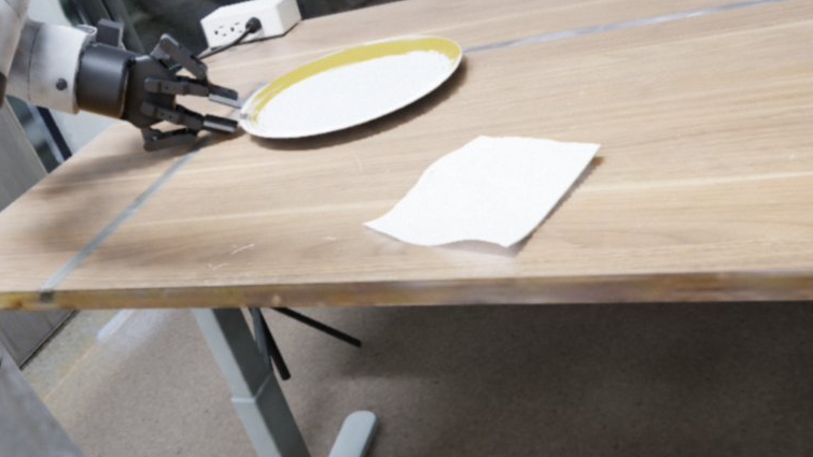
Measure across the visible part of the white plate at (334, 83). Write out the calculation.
True size ≈ 26.2 cm
Edges: (240, 123), (461, 50)
Apparent size = √((461 - 240)² + (123 - 50)²) = 233 px
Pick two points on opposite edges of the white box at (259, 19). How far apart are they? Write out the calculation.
True size ≈ 15.4 cm
Edges: (204, 35), (298, 9)
Apparent size = √((298 - 204)² + (35 - 9)²) = 98 px
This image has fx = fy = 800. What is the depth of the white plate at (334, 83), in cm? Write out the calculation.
Distance from the camera = focal length · true size / apparent size = 800 · 26.2 / 233 = 90.0 cm
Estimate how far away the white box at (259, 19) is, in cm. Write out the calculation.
Distance from the camera = focal length · true size / apparent size = 800 · 15.4 / 98 = 125.7 cm
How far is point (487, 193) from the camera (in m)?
0.64
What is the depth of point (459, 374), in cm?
184.7
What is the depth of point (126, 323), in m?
2.50
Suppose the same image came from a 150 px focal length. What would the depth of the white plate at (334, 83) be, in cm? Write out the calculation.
Distance from the camera = focal length · true size / apparent size = 150 · 26.2 / 233 = 16.9 cm
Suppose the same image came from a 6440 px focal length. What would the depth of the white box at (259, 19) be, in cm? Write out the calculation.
Distance from the camera = focal length · true size / apparent size = 6440 · 15.4 / 98 = 1012.0 cm
